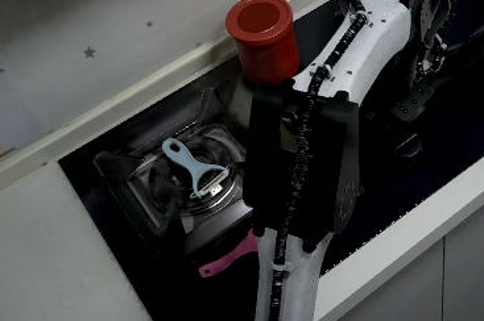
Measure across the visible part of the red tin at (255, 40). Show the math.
True size ≈ 9.6 cm
Endpoints: (234, 44), (294, 35)
Size in the image = √((294 − 234)² + (44 − 35)²) = 61 px
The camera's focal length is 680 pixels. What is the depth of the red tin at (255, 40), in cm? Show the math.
Depth = focal length × true size ÷ size in the image = 680 × 9.6 ÷ 61 = 107.0 cm
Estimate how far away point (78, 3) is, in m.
0.997
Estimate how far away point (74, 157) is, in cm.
110.9
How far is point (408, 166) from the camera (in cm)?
102.1
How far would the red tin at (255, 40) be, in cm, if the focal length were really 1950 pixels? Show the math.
Depth = focal length × true size ÷ size in the image = 1950 × 9.6 ÷ 61 = 306.9 cm
